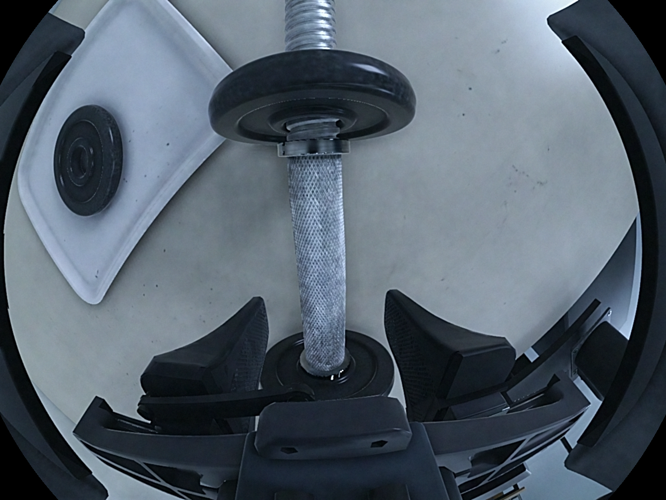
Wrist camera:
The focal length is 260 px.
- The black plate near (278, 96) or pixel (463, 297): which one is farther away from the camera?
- Pixel (463, 297).
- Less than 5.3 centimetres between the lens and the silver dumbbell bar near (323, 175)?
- No.
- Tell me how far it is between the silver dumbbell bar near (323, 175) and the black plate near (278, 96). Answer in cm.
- 4.2 centimetres.
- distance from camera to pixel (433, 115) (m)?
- 0.150 metres.
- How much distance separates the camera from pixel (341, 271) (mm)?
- 127 millimetres.
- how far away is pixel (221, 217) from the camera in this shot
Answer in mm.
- 168 millimetres.
